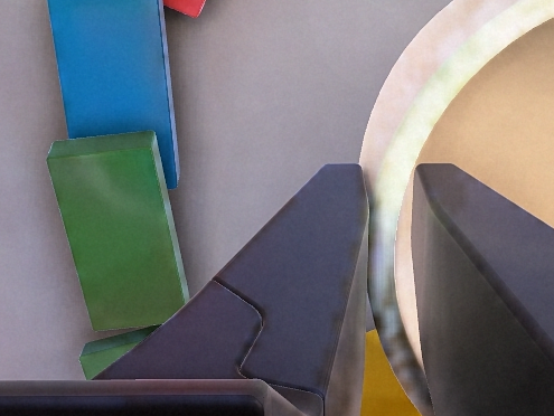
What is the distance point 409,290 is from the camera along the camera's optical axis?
124mm

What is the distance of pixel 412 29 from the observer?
0.213 metres

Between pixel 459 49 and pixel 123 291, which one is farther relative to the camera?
pixel 123 291

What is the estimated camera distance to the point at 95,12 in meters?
0.196

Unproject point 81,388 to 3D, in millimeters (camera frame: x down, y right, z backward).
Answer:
(7, -7, -38)

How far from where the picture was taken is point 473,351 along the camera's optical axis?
84 mm

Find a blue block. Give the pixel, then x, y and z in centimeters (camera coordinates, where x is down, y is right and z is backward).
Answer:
(131, 27), at (-3.5, -2.8, -19.7)

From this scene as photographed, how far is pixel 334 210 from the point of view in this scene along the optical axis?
0.093m

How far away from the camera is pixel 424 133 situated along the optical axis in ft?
0.312

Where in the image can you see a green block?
(95, 180)

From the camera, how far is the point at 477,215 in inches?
3.58

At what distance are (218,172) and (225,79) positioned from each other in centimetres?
2.0

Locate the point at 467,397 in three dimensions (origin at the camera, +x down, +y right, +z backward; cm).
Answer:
(1.6, 1.6, -8.7)

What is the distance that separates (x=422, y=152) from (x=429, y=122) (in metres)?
0.043

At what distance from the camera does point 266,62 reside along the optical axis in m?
0.215

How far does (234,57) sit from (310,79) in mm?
17

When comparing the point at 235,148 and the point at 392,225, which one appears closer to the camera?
the point at 392,225

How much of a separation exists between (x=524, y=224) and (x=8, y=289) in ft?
0.539

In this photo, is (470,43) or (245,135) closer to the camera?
(470,43)
